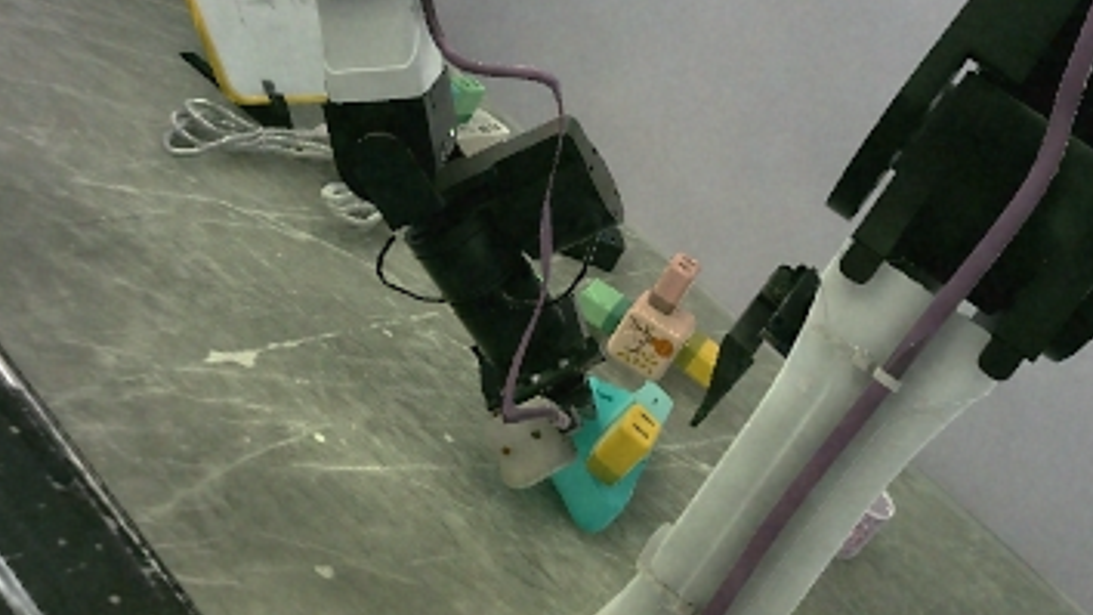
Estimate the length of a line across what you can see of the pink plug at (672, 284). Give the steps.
Actual span ≈ 5.8 cm
Edge pixels: (657, 311), (690, 256)
Span in the image = sqrt((690 - 657)^2 + (311 - 256)^2) = 64 px
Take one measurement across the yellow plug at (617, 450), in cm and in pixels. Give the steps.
Actual span ≈ 5.6 cm
Edge pixels: (593, 475), (651, 417)
Span in the image = sqrt((651 - 593)^2 + (475 - 417)^2) = 82 px
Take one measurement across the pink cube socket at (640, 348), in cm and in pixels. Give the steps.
Actual span ≈ 5.9 cm
Edge pixels: (628, 367), (663, 315)
Span in the image = sqrt((663 - 628)^2 + (367 - 315)^2) = 63 px
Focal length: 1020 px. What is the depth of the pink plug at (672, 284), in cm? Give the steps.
Distance from the camera = focal length * actual span / span in the image = 1020 * 5.8 / 64 = 92.4 cm
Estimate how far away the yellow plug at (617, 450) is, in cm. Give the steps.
Distance from the camera = focal length * actual span / span in the image = 1020 * 5.6 / 82 = 69.7 cm
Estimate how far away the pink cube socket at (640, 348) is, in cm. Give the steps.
Distance from the camera = focal length * actual span / span in the image = 1020 * 5.9 / 63 = 95.5 cm
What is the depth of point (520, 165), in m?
0.591
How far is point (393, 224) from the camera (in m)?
0.584
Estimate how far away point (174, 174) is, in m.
0.805
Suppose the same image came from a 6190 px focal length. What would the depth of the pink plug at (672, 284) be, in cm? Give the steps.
Distance from the camera = focal length * actual span / span in the image = 6190 * 5.8 / 64 = 561.0 cm
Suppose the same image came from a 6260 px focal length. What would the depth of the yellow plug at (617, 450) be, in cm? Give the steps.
Distance from the camera = focal length * actual span / span in the image = 6260 * 5.6 / 82 = 427.5 cm
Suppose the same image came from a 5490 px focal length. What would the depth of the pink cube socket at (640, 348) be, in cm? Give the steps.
Distance from the camera = focal length * actual span / span in the image = 5490 * 5.9 / 63 = 514.1 cm
